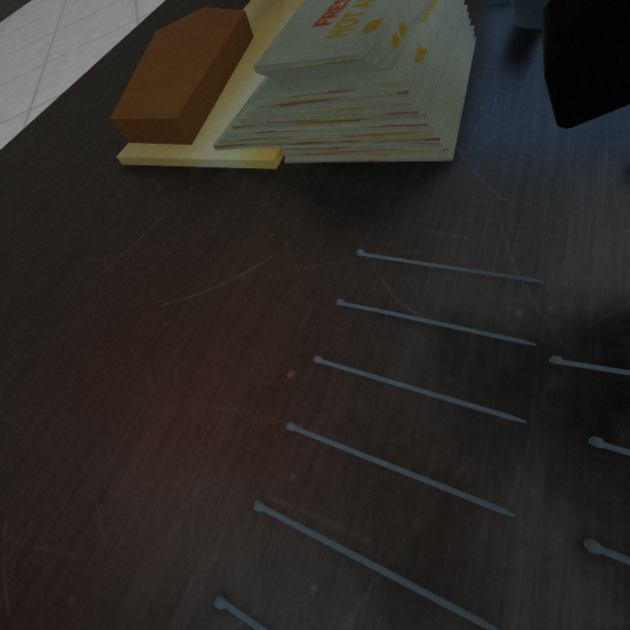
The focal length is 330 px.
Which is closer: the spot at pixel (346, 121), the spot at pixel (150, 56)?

It looks like the spot at pixel (346, 121) is nearer.

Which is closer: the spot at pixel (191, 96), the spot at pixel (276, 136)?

It looks like the spot at pixel (276, 136) is nearer.

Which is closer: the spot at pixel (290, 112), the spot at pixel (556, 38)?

It looks like the spot at pixel (556, 38) is nearer.

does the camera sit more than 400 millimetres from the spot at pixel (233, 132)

no

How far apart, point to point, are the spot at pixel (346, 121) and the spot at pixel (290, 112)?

Around 48 millimetres.

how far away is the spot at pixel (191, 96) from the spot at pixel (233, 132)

roughly 82 millimetres

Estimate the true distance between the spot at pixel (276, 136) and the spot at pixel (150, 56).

279 millimetres

